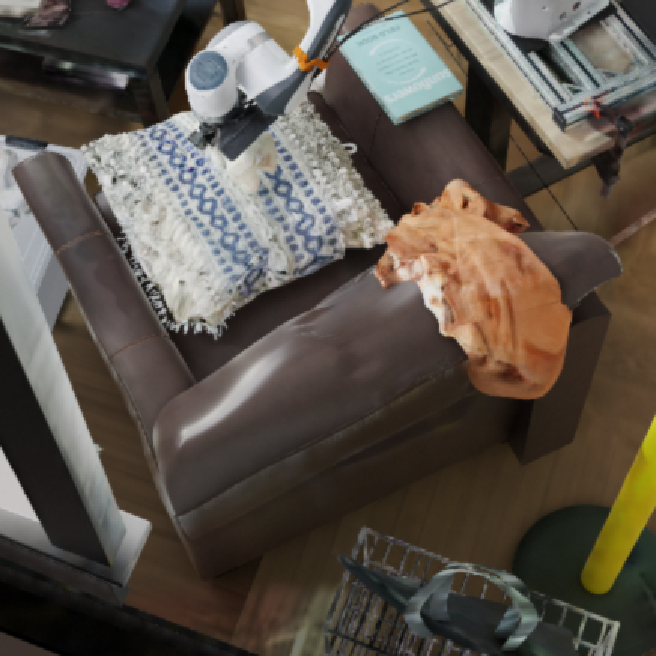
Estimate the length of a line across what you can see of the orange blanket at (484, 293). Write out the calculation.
True size ≈ 21.4 cm
Endpoints: (442, 333), (531, 251)
Apparent size = sqrt((531 - 442)^2 + (333 - 251)^2) = 121 px
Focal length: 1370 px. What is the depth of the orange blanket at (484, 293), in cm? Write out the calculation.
Distance from the camera = focal length * true size / apparent size = 1370 * 21.4 / 121 = 242.3 cm
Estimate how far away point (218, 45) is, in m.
2.354
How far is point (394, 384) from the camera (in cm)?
229.9
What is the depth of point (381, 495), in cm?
294.3
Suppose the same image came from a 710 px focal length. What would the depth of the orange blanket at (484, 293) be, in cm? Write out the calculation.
Distance from the camera = focal length * true size / apparent size = 710 * 21.4 / 121 = 125.6 cm
